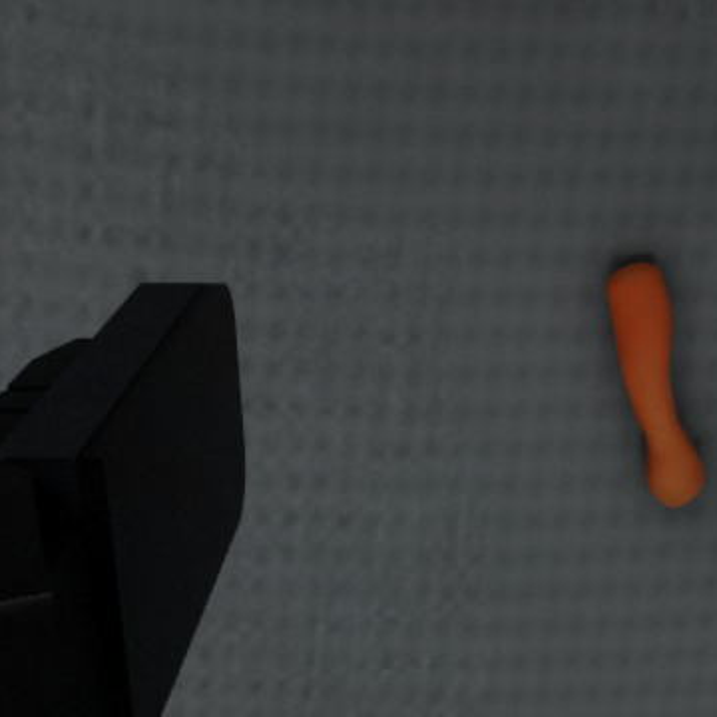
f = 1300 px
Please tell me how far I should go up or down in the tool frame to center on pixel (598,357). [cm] 9.0 down
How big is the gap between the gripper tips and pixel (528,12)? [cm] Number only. 25.6
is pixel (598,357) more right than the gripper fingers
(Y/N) Y
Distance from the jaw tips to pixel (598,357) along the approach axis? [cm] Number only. 24.6
